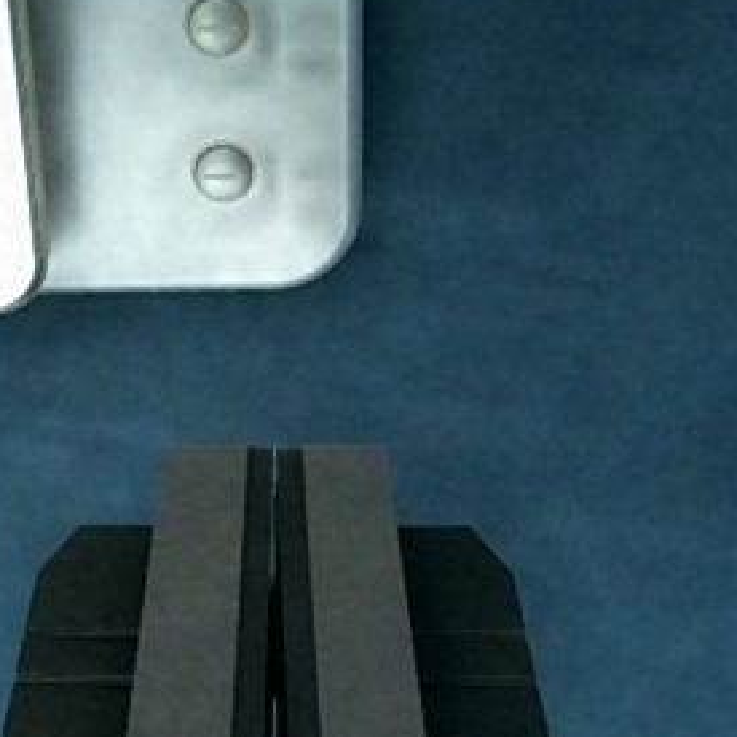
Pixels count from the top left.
Distance of point 33,234 from the lens?
0.144 m
What's the depth of point 395,620 in this frame?
0.098 m
i need the depth for point 641,207
0.164 m
Tell me the distance from the viewpoint to point 210,65.
0.146 m
What distance separates point 202,33 from the camera?
0.143 m
What distance is point 12,470 from the camera at?
0.174 m
I want to know how far point 242,478 is from the camera.
0.109 m
